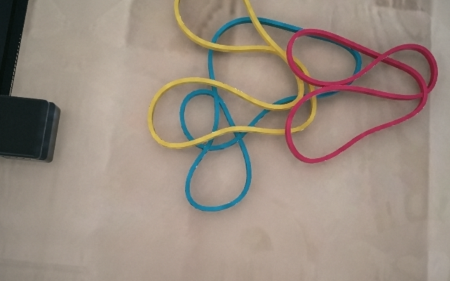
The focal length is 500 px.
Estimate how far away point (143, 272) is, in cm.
20.9
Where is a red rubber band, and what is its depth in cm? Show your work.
Location: (340, 83)
Endpoints: (304, 96), (427, 98)
Span in pixels = √((427 − 304)² + (98 − 96)²) = 123 px
True span ≈ 5.7 cm
Distance = focal length × true span / span in pixels = 500 × 5.7 / 123 = 23.2 cm
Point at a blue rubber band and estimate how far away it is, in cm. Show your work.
Location: (205, 147)
Endpoints: (218, 144), (218, 210)
Span in pixels = 210 − 144 = 66 px
True span ≈ 2.8 cm
Distance = focal length × true span / span in pixels = 500 × 2.8 / 66 = 21.2 cm
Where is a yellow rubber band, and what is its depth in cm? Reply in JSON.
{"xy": [171, 146], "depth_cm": 21.3}
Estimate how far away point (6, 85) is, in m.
0.226
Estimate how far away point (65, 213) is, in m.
0.212
